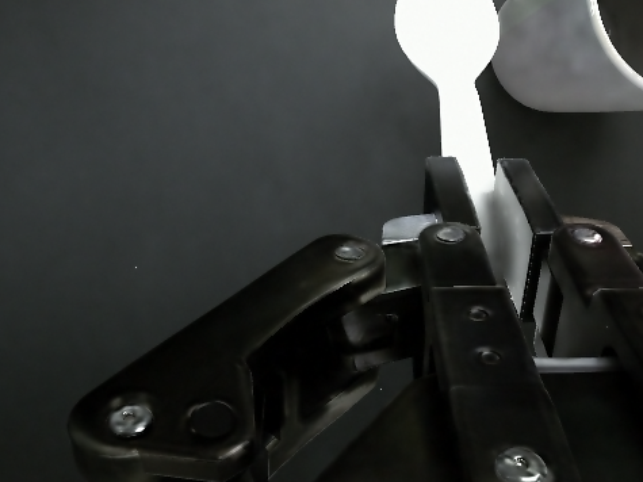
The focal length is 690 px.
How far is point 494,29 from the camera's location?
20.5 cm

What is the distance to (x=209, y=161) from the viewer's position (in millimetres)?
350

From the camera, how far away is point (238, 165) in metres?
0.351

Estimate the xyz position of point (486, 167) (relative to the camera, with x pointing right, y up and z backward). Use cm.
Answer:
(4.1, 1.9, -17.2)

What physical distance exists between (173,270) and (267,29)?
13.1 cm

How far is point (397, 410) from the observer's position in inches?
3.53

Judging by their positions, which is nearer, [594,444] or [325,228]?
[594,444]

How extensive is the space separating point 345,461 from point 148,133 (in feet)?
0.949

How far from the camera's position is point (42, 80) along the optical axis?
33.9 cm

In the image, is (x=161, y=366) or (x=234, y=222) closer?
(x=161, y=366)

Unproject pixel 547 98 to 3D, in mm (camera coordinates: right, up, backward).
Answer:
(104, 66, -314)

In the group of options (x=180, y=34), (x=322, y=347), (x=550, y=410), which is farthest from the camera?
(x=180, y=34)

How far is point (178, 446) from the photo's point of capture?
82mm

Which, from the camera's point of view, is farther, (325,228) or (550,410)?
(325,228)

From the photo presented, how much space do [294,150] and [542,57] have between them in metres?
0.130

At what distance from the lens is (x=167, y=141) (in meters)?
0.347

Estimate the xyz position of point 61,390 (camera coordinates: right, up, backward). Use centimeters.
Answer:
(-13.1, -7.5, -35.6)

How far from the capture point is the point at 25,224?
34.6 centimetres

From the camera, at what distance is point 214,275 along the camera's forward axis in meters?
0.356

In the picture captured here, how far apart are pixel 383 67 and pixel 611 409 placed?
0.941ft

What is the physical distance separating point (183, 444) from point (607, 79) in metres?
0.218

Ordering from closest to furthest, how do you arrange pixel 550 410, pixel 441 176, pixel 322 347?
pixel 550 410, pixel 322 347, pixel 441 176

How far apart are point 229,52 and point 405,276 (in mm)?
251
